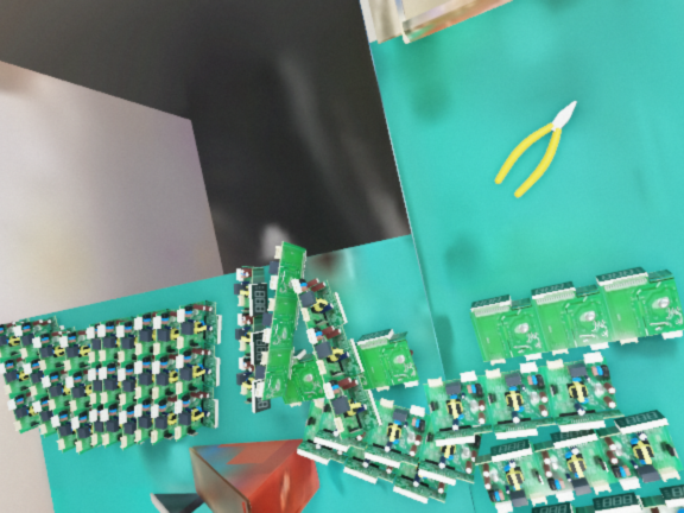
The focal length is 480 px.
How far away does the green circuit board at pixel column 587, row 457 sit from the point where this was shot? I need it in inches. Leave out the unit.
21.8

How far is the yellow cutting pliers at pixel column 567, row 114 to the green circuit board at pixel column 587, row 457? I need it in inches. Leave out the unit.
15.5

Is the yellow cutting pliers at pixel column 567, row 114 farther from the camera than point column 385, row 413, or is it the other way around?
point column 385, row 413

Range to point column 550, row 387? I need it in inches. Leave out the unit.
21.7

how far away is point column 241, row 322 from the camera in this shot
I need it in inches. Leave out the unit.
29.0

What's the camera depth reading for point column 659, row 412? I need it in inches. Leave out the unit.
20.7

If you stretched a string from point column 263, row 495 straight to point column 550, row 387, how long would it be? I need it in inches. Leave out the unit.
14.5

